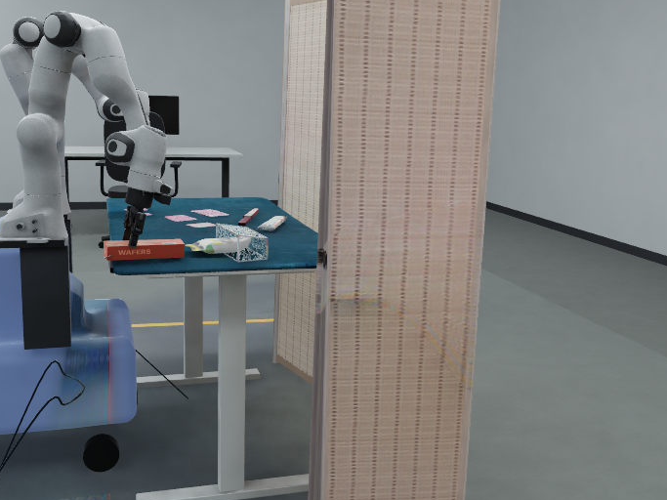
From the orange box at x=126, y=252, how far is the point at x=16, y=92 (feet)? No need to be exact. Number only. 3
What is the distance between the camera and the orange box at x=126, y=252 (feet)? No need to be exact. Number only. 7
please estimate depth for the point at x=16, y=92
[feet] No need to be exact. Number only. 9
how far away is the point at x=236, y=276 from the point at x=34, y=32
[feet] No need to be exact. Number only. 4
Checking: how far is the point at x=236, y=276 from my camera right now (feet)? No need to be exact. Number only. 8
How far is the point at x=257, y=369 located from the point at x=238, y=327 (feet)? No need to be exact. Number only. 4
